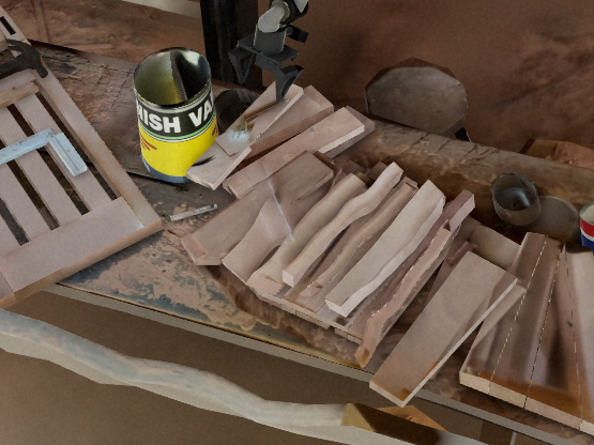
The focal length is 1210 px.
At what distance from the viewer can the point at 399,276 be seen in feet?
7.111

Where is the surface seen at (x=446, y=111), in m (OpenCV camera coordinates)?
(0.333, -0.246, 2.723)

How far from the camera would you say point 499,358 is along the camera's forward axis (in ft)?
6.814

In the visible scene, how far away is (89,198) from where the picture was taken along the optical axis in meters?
2.349

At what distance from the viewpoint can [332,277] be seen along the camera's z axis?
215.5 cm

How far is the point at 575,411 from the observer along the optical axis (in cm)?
201.7

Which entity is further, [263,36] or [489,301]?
[263,36]

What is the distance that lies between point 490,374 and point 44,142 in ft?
3.322

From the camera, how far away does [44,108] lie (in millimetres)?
2501

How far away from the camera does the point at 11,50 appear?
2.647 meters

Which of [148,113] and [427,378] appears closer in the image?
[427,378]

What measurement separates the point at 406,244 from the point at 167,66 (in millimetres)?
604

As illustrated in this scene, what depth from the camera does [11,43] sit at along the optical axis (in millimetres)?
2588

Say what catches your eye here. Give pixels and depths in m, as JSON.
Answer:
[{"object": "open metal tin", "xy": [511, 203], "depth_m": 2.334}, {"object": "wooden slat", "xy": [437, 247], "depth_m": 2.193}, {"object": "pale board", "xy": [213, 163], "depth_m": 2.350}, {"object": "large yellow can", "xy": [164, 97], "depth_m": 2.453}]

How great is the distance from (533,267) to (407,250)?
0.740 ft

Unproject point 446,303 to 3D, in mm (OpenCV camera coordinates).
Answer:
(262, 142, 2133)

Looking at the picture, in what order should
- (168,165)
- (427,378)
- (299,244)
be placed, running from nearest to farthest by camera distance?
1. (427,378)
2. (299,244)
3. (168,165)

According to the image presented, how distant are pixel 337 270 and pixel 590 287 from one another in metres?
0.445
